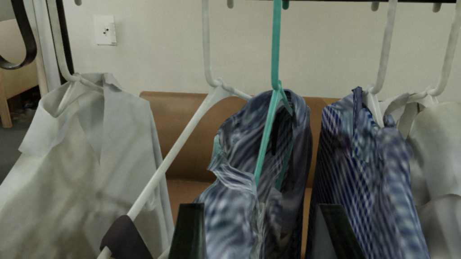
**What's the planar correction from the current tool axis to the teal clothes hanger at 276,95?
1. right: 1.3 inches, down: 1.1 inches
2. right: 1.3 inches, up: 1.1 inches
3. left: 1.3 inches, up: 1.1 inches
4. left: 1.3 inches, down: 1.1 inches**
1.

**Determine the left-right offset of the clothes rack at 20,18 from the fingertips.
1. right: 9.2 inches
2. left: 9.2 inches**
2.

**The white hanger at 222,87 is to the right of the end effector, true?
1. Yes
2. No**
2.

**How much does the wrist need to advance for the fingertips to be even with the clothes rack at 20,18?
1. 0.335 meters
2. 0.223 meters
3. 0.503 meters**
1.

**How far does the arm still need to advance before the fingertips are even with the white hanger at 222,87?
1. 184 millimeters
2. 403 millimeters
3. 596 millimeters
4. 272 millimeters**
4.

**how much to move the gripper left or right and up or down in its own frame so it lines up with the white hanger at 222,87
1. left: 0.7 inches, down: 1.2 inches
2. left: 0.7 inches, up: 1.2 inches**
1.

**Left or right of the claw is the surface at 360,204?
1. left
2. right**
2.

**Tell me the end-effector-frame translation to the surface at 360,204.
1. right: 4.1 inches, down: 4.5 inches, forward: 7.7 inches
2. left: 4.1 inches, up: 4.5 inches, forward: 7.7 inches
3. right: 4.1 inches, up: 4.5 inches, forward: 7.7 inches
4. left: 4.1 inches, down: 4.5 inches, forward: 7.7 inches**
1.

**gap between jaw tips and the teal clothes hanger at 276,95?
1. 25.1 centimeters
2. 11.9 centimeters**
1.

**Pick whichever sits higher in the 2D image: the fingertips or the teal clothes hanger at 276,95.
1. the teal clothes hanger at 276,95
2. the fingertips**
1.

